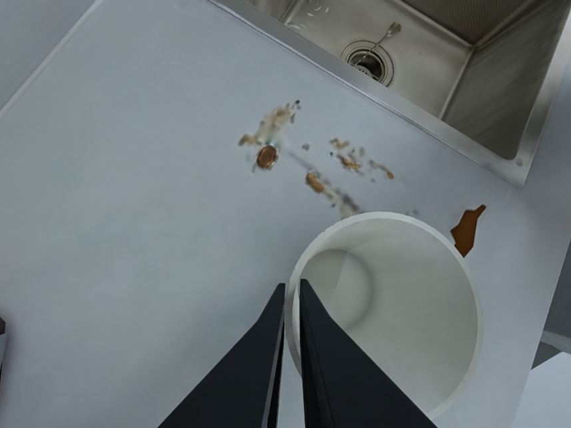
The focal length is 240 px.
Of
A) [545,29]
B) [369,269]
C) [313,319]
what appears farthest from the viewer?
[545,29]

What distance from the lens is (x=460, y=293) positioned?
12.1 cm

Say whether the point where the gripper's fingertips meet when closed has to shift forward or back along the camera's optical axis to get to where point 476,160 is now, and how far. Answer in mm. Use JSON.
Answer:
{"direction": "forward", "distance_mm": 169}

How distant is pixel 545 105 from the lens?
310 millimetres

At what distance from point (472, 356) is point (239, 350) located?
111mm

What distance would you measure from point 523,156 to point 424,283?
0.906 ft

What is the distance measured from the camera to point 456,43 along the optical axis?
0.517m

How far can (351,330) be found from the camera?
0.551 feet

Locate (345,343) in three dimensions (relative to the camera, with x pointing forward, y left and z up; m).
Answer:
(0.063, -0.015, -0.034)

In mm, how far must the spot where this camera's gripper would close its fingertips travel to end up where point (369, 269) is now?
87

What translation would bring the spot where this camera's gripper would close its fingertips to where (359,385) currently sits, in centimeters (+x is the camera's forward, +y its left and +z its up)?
(-6.4, -1.2, 0.2)

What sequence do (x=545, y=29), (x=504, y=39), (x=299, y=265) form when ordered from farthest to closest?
(x=504, y=39) → (x=545, y=29) → (x=299, y=265)

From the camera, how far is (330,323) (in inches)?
2.85

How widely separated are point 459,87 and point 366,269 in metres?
0.526

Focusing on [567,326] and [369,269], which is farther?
[567,326]

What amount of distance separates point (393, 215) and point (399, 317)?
7.7 cm

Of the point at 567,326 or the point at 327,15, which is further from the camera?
the point at 327,15

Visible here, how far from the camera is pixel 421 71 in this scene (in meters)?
0.494

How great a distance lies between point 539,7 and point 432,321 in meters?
0.584

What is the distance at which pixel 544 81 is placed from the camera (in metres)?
0.315

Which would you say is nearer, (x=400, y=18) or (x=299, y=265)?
(x=299, y=265)

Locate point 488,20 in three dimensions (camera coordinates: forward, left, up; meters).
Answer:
(0.481, -0.393, 0.375)

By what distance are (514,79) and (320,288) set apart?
17.59 inches

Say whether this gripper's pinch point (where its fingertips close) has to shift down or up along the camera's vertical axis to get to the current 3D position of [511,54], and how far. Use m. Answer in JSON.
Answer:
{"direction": "up", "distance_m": 0.299}

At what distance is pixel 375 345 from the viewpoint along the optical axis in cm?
14.9

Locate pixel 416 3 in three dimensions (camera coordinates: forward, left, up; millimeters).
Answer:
(508, -268, 436)

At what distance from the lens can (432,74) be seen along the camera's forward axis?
0.498 metres
